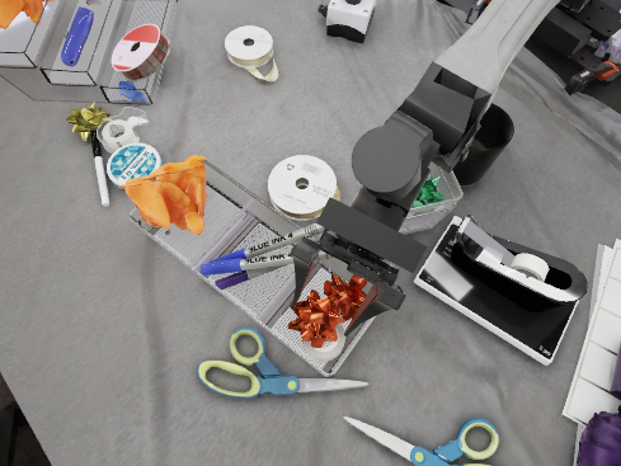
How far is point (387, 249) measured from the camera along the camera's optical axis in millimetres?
359

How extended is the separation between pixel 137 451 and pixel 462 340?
0.413 meters

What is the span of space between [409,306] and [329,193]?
0.192 m

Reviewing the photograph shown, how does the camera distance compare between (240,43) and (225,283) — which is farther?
(240,43)

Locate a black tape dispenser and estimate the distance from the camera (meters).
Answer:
[473, 253], 0.548 meters

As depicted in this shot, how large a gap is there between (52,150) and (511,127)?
67.6 cm

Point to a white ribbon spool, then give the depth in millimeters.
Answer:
[243, 52], 744 millimeters

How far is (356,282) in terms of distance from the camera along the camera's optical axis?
1.767 ft

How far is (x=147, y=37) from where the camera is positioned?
0.698m

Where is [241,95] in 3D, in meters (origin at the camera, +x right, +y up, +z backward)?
(-0.115, 0.231, -0.732)

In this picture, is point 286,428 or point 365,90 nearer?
point 286,428

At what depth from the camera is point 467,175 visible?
62.0 centimetres

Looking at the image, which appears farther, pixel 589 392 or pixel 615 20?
pixel 615 20

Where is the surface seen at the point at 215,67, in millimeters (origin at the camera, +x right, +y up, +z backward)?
(-165, 286, -755)

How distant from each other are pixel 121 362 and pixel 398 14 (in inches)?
29.62

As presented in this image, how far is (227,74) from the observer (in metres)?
0.749

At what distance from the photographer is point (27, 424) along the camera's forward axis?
1.169 metres

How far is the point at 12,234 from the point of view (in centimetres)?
61.7

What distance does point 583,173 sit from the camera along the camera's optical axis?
0.672 meters
